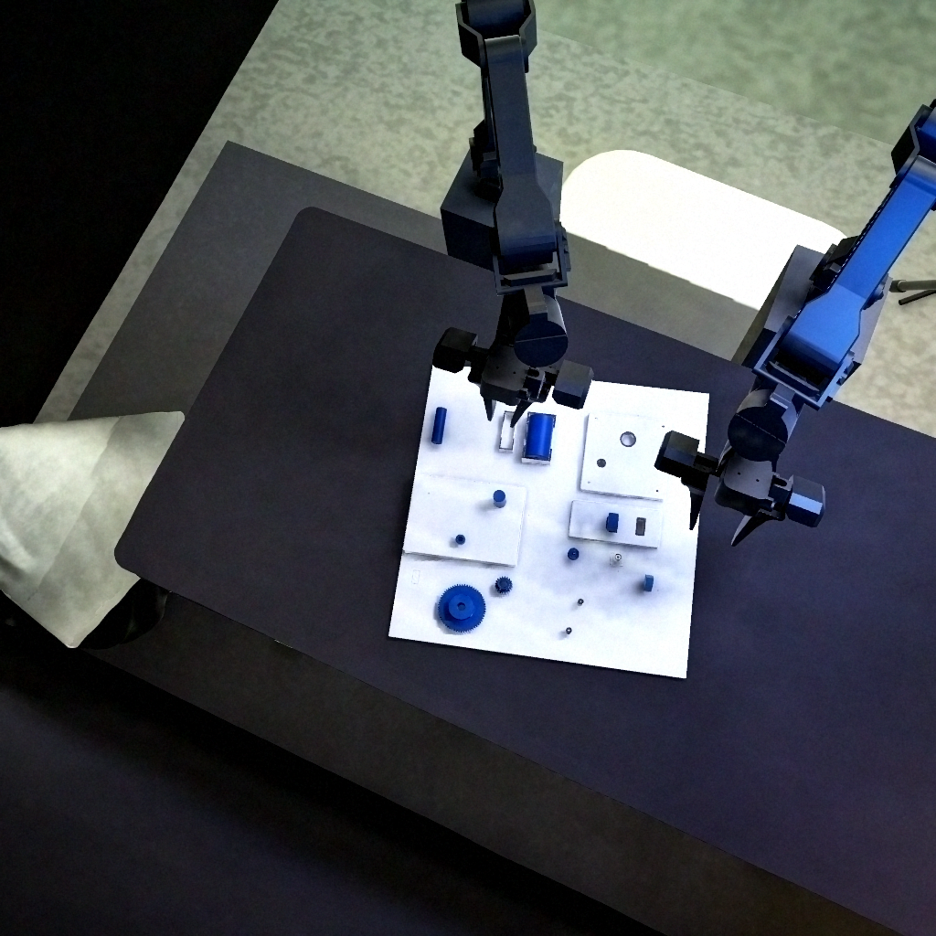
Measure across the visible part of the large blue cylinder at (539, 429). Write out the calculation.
Actual span ≈ 6.0 cm
Edge pixels: (536, 457), (541, 414)
Span in the image = sqrt((541 - 536)^2 + (457 - 414)^2) = 43 px
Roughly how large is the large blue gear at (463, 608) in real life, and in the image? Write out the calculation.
Actual span ≈ 6.1 cm
Edge pixels: (438, 608), (486, 608)
Span in the image = 486 - 438 = 48 px
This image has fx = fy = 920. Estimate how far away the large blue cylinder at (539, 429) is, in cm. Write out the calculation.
Distance = focal length * actual span / span in the image = 920 * 6.0 / 43 = 128.4 cm
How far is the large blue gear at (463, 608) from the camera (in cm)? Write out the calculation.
Distance = focal length * actual span / span in the image = 920 * 6.1 / 48 = 116.9 cm
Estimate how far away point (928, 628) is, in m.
1.17
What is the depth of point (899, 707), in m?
1.15
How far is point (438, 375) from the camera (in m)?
1.29
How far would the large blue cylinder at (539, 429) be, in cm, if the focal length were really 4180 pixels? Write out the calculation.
Distance = focal length * actual span / span in the image = 4180 * 6.0 / 43 = 583.3 cm
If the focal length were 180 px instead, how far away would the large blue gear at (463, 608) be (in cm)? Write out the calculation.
Distance = focal length * actual span / span in the image = 180 * 6.1 / 48 = 22.9 cm
